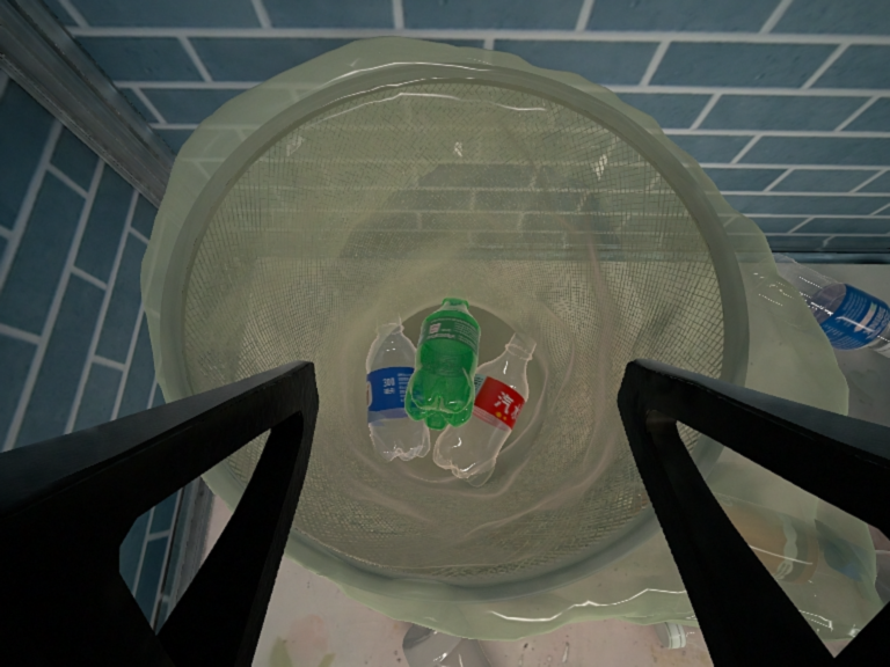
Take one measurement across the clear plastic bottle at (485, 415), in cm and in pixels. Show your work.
True size ≈ 15.6 cm
Edges: (453, 474), (530, 337)
Size in the image = √((530 - 453)² + (474 - 337)²) = 157 px
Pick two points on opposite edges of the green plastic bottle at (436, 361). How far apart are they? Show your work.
True size ≈ 5.9 cm
Edges: (414, 358), (476, 368)
Size in the image = √((476 - 414)² + (368 - 358)²) = 63 px
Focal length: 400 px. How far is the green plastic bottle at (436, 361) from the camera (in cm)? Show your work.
Depth = focal length × true size / size in the image = 400 × 5.9 / 63 = 37.5 cm
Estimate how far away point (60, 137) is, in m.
0.311
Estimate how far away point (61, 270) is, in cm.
31.0
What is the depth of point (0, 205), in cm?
26.8
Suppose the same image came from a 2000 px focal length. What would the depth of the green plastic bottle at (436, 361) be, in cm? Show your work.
Depth = focal length × true size / size in the image = 2000 × 5.9 / 63 = 187.3 cm
